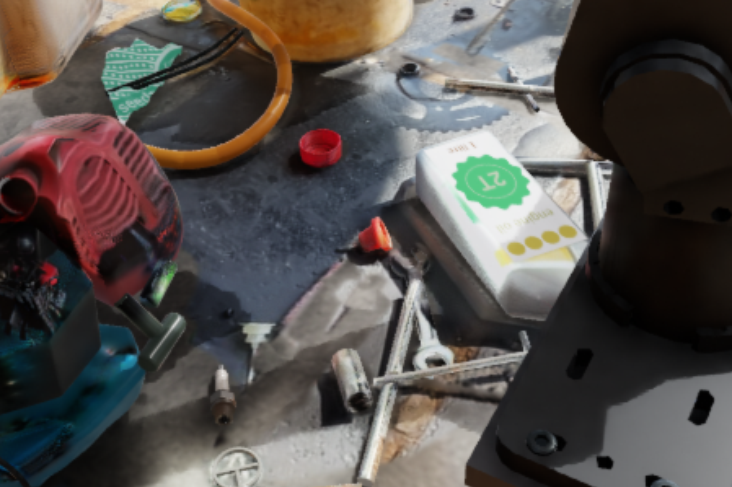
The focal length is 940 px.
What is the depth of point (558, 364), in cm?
32.8
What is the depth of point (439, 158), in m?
0.854
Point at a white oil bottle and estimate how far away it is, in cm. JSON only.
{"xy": [491, 240], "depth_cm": 77.0}
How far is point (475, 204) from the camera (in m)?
0.803
